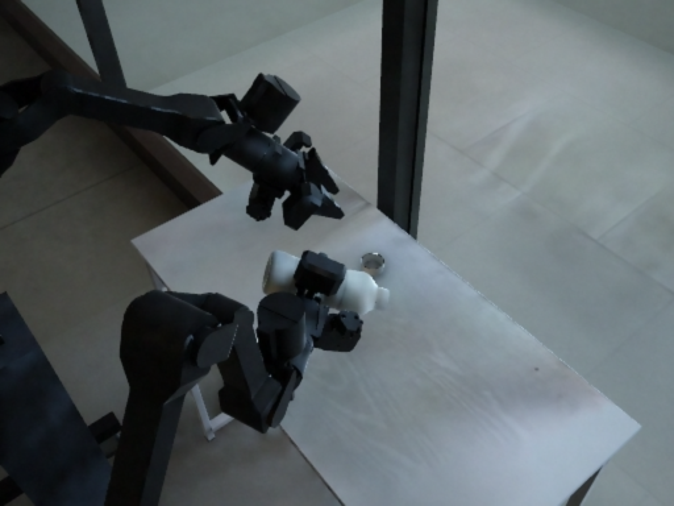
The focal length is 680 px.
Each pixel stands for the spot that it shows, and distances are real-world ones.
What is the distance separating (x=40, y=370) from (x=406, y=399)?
55.8cm

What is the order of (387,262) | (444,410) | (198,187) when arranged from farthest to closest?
(198,187), (387,262), (444,410)

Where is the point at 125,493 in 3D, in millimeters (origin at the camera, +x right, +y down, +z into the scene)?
(-195, 222, 626)

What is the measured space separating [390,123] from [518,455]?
0.56 m

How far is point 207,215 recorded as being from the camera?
4.175ft

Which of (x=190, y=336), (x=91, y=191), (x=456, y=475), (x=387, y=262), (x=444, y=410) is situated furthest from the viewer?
(x=91, y=191)

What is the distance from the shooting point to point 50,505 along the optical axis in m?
1.25

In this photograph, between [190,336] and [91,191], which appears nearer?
[190,336]

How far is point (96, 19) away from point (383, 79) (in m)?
1.54

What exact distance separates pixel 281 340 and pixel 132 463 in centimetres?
23.0

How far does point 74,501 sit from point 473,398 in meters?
0.80

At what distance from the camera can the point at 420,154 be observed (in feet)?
4.00

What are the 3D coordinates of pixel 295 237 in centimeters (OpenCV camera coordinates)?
(-7.5, -2.7, 122.7)

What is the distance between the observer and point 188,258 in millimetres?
1198

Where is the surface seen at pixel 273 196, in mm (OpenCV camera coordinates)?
(-94, -83, 1000)

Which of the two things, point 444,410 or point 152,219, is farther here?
point 152,219

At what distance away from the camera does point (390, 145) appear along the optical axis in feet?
3.88

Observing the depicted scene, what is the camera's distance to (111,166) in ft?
8.31

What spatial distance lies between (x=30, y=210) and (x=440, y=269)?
1753mm

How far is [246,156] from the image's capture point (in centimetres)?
94.4

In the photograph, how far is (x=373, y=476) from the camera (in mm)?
917

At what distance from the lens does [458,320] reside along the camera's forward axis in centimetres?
109.1
